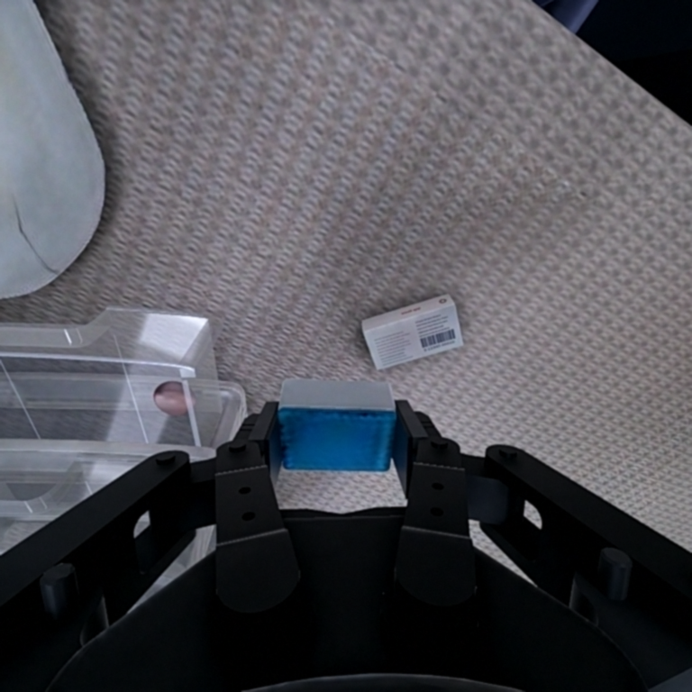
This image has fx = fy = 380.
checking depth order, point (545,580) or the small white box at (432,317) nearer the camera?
point (545,580)
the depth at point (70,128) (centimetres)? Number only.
17.4
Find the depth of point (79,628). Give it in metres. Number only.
0.065
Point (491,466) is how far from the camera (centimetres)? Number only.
10.6
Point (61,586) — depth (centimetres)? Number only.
6.6
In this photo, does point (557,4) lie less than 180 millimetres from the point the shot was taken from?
no
